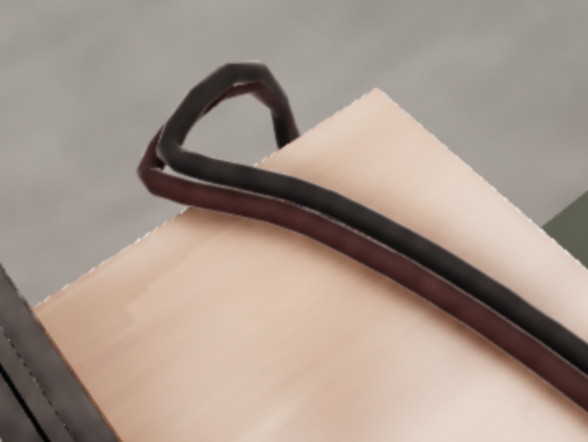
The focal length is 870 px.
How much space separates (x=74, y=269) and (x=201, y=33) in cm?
44.1

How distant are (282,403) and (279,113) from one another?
0.12 metres

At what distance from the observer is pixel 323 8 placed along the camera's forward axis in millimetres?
1381

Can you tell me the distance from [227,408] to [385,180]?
7.8 centimetres

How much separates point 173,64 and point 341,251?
1.16 meters

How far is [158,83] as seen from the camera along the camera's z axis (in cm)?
132.5

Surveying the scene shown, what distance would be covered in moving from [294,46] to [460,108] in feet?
0.92

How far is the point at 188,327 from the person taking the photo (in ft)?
0.74

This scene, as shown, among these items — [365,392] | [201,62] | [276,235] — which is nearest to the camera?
[365,392]

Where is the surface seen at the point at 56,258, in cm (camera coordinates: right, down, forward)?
(-31.1, 4.9, 117.0)

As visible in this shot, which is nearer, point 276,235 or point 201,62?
point 276,235

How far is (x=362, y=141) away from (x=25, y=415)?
11.8 cm

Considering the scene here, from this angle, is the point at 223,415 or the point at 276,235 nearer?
the point at 223,415

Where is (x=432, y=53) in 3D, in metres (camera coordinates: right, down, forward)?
(0.210, -0.254, 1.307)

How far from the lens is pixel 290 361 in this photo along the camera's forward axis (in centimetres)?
21.8

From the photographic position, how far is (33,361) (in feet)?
0.67

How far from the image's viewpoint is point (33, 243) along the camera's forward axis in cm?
118.7

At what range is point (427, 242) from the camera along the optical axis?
0.22 meters

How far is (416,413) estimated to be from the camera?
0.21m

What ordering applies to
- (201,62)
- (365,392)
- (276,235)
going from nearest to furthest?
(365,392) → (276,235) → (201,62)

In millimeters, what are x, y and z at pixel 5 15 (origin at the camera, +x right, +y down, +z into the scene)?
(-461, -329, 1440)

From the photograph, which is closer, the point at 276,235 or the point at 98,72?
the point at 276,235

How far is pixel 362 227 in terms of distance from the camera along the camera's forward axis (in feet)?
0.75
